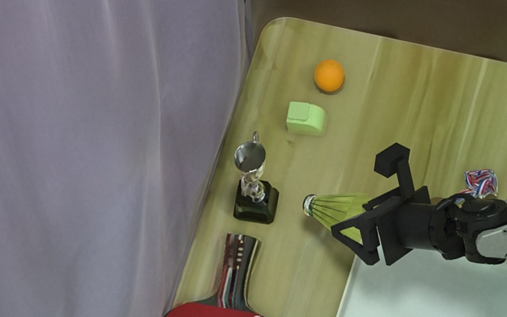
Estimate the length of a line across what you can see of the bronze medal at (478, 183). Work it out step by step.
Actual size ≈ 4.2 cm
Opposite edges: (466, 183), (497, 183)
Apparent size = 497 - 466 = 31 px
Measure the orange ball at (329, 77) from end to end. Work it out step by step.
Actual size ≈ 4.6 cm
Opposite edges: (329, 59), (329, 92)
Apparent size = 92 - 59 = 33 px
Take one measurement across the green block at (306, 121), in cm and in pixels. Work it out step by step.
Actual size ≈ 4.3 cm
Opposite edges: (305, 134), (308, 103)
Apparent size = √((308 - 305)² + (134 - 103)²) = 31 px
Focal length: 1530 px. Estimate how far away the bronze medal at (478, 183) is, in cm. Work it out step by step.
Distance = focal length × actual size / apparent size = 1530 × 4.2 / 31 = 207.3 cm
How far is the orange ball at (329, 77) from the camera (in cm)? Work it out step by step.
Distance = focal length × actual size / apparent size = 1530 × 4.6 / 33 = 213.3 cm
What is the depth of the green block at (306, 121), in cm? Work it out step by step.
Distance = focal length × actual size / apparent size = 1530 × 4.3 / 31 = 212.2 cm
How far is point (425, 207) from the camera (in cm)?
188.5
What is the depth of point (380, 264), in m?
2.04
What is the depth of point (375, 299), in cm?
201.3
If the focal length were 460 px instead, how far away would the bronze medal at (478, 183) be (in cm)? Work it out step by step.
Distance = focal length × actual size / apparent size = 460 × 4.2 / 31 = 62.3 cm
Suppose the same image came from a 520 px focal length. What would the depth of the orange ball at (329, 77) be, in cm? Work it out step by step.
Distance = focal length × actual size / apparent size = 520 × 4.6 / 33 = 72.5 cm
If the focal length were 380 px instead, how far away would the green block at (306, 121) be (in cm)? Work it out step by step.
Distance = focal length × actual size / apparent size = 380 × 4.3 / 31 = 52.7 cm
